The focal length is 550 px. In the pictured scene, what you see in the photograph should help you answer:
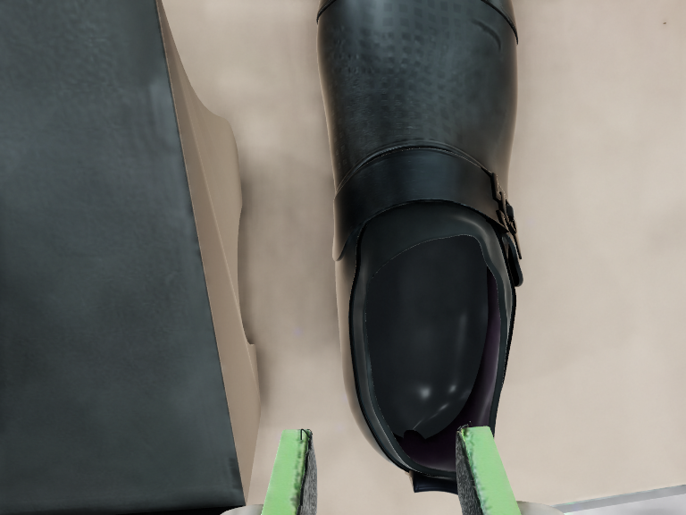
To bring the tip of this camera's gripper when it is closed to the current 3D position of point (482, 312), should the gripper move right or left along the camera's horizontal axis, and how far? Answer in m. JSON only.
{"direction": "right", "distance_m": 0.054}

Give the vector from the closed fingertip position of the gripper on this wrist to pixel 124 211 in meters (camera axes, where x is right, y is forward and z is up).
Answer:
(-0.083, 0.027, 0.070)

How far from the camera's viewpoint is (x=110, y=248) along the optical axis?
18.8cm

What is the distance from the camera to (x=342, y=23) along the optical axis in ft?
0.73

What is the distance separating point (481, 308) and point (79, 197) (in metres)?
0.18

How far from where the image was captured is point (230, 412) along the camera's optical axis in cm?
23.6

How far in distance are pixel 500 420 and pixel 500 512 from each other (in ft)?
0.74

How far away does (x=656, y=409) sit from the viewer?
0.33m

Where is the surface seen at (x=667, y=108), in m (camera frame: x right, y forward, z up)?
(0.166, 0.283, 0.076)

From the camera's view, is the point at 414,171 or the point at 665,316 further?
the point at 665,316

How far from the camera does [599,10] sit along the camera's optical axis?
0.879ft

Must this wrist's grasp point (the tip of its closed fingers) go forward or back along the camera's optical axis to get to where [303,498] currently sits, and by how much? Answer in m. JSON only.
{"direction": "back", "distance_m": 0.029}

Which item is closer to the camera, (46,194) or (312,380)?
(46,194)

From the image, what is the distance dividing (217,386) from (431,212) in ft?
0.36

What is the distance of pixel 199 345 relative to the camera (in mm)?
212

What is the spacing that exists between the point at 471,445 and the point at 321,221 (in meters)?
0.17

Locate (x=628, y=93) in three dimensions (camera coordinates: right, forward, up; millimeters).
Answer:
(144, 280, 83)

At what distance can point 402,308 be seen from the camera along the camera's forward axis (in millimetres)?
270

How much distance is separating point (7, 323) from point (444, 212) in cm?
16.2

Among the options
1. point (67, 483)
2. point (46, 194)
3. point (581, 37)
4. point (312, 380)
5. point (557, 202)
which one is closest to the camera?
point (46, 194)

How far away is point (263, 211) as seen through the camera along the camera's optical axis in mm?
286

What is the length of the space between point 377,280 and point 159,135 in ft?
0.41

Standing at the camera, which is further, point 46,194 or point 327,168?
point 327,168

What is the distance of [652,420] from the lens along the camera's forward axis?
336 millimetres

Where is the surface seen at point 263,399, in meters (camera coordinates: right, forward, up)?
(-0.045, 0.316, -0.081)

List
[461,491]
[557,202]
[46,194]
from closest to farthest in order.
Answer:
1. [461,491]
2. [46,194]
3. [557,202]

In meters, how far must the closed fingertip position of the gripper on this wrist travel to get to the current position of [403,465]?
0.08
